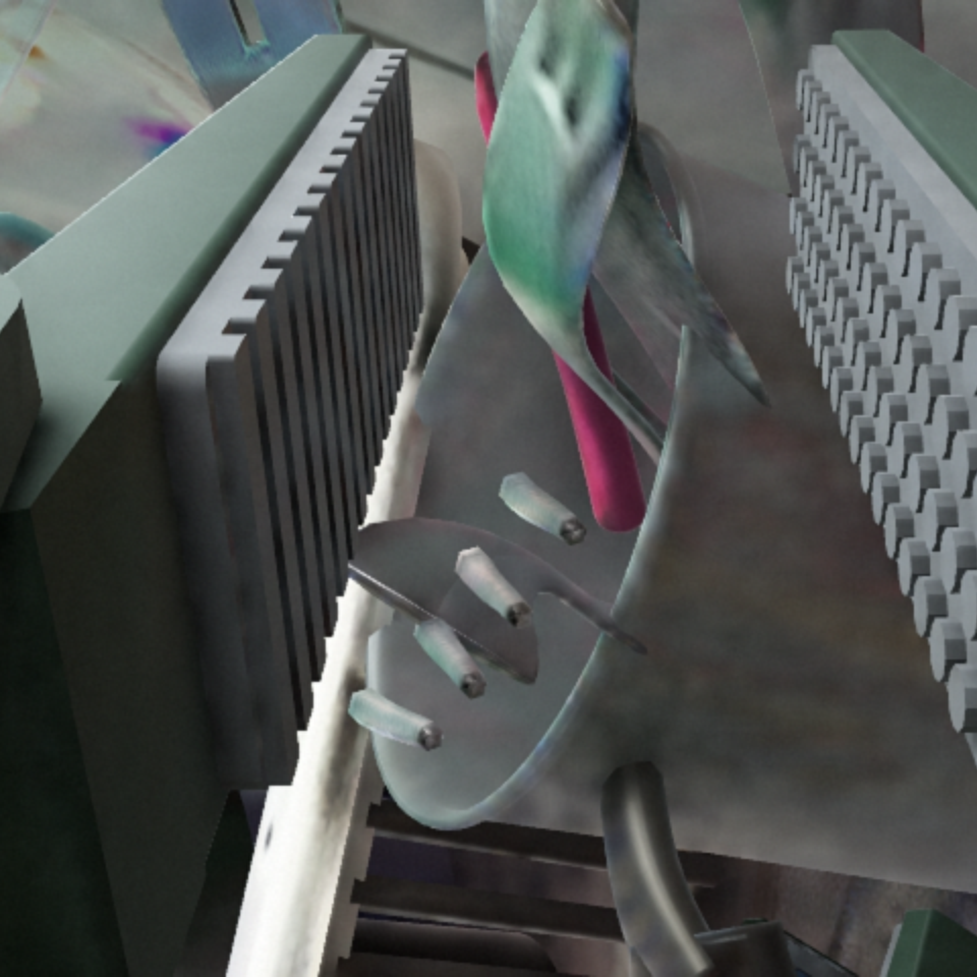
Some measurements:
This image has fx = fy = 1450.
Question: Exercise: find the lateral displacement from the fingertips to the point at column 831, row 544. Answer in cm.
Answer: right 3 cm

Question: how much sideways and how much vertical for the gripper to target the point at column 461, row 794
Answer in cm.
Answer: left 2 cm / down 11 cm

Question: How far does the camera sit from the point at column 461, row 794 in cm?
Answer: 21 cm

Question: Are my finger tips less than 4 cm off from the point at column 554, row 800? Write 1 for yes and 0 for no.
Answer: 0

